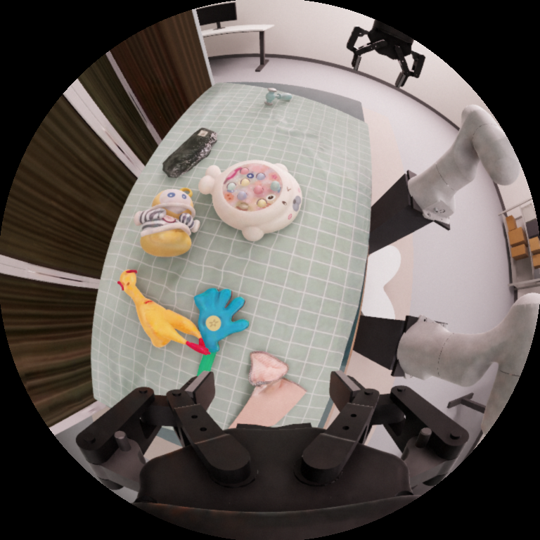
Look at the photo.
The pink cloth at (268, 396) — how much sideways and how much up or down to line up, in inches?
left: 0.2 inches / down: 6.2 inches
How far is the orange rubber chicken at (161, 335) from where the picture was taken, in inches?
approximately 13.4 inches
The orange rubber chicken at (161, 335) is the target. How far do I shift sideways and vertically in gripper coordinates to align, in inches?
left: 9.3 inches / down: 1.0 inches
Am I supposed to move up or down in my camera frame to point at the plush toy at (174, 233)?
up
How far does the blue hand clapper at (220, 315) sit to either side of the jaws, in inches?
left: 4.3 inches
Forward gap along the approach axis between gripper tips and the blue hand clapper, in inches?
approximately 10.3 inches
